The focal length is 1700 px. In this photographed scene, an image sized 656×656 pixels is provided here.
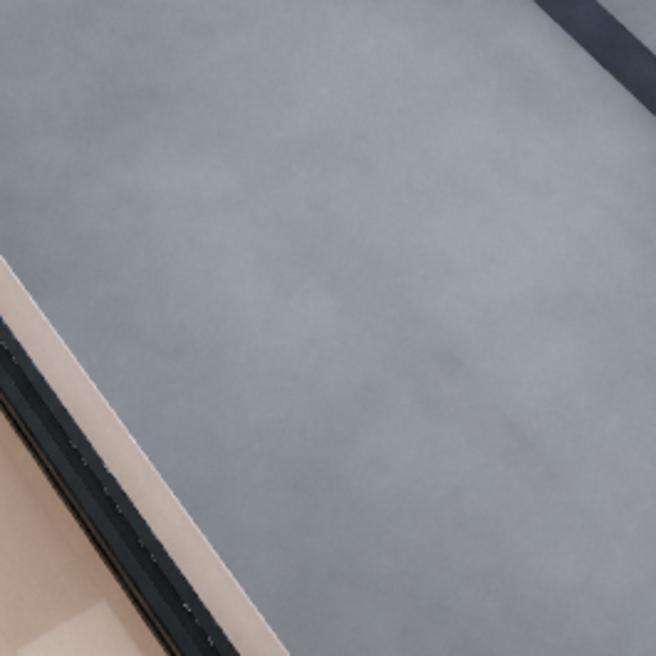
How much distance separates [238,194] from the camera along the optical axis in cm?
179.6

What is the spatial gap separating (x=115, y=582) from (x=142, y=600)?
26 mm

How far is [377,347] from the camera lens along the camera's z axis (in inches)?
67.23

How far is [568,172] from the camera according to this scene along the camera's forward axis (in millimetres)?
1868

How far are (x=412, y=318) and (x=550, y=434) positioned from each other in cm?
18.2

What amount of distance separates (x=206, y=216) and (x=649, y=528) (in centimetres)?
54.3

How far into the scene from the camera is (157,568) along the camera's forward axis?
27.69 inches

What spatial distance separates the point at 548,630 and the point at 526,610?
0.085ft

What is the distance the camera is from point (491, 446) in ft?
5.45

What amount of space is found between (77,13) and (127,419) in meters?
0.54

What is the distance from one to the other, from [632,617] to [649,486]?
140 mm

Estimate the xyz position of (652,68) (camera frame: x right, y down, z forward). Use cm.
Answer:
(37.2, -29.9, 196.9)

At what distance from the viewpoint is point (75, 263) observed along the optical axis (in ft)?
5.64

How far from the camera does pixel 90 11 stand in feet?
6.30

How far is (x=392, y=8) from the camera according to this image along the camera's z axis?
197.7 centimetres

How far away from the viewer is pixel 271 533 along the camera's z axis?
1.58 metres

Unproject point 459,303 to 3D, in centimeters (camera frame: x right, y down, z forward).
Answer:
(13.4, -2.6, 175.1)

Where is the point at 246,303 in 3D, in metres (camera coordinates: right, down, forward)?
(-0.082, -0.025, 1.718)
